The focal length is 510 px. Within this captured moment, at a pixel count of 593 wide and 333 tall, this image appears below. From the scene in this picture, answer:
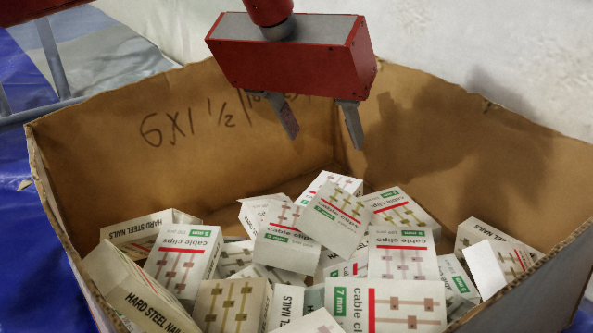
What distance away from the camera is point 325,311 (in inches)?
14.16

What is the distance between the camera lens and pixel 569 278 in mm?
424

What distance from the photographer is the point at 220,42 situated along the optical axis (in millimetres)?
514

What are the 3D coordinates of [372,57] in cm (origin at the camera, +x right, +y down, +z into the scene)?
(7.5, -10.8, 50.0)

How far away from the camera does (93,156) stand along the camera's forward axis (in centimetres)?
56.7

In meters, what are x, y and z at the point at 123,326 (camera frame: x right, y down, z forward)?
(-0.097, 0.090, 0.285)

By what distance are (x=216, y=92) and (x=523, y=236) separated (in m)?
0.387

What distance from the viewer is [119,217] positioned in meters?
0.617

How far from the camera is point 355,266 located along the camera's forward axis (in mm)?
516

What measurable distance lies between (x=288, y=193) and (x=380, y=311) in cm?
35.2

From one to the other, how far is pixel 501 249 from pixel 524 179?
0.090 m

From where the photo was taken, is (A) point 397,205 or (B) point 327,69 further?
(A) point 397,205

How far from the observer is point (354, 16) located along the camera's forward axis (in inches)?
18.45

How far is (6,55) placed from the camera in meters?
1.335

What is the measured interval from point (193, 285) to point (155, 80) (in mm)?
244

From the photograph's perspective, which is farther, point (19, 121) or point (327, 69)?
point (19, 121)

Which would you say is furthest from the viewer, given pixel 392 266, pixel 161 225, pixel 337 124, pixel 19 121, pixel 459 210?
pixel 19 121
